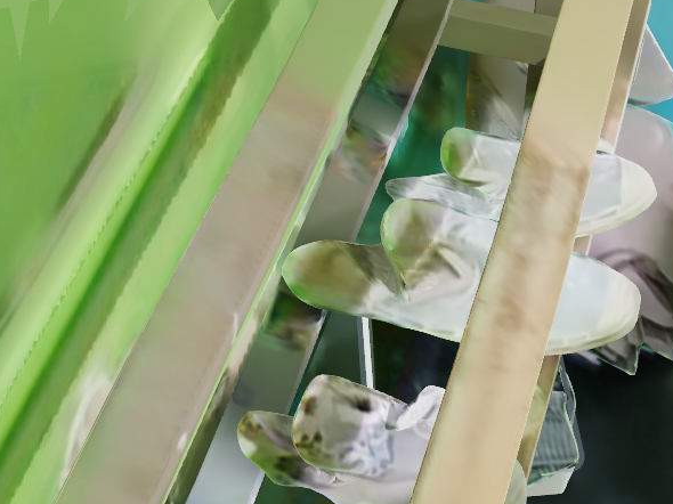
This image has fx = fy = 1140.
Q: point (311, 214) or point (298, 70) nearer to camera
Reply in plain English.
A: Out of point (311, 214) and point (298, 70), closest to the camera is point (298, 70).
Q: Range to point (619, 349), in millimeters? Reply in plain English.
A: Point (619, 349) is at a depth of 999 millimeters.
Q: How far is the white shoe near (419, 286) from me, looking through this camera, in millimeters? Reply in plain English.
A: The scene depth at the white shoe near (419, 286) is 786 millimeters.
